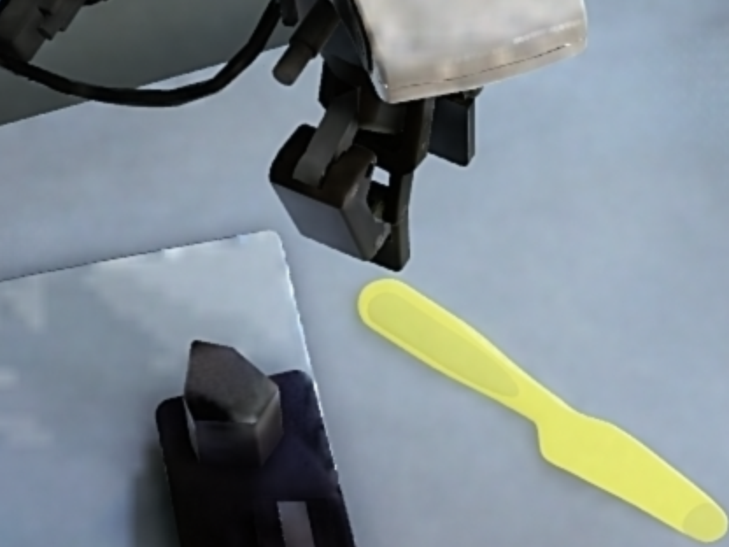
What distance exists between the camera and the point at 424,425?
105.1cm

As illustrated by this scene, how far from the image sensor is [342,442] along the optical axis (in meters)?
1.05

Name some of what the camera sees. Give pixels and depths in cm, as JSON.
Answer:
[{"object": "yellow utensil", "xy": [631, 479], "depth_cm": 103.4}, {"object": "black holder", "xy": [249, 440], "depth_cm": 100.2}]

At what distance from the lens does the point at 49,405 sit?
1051mm

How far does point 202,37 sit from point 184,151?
0.424ft

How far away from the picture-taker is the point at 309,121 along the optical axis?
3.673 feet

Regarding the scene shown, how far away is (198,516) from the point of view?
3.319 feet

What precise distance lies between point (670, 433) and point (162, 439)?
0.19 m

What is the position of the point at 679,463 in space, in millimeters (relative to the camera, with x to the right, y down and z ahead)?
(120, 73, 1041)

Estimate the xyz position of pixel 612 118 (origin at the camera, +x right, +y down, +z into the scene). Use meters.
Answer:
(0.101, -0.064, 1.119)

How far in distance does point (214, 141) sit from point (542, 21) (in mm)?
356

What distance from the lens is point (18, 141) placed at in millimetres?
1115

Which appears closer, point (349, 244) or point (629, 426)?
point (349, 244)

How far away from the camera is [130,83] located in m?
1.24

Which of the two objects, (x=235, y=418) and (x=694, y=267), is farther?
(x=694, y=267)

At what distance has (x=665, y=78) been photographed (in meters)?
1.13

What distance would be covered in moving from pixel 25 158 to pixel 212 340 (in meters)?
0.12

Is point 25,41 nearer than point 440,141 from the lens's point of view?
Yes
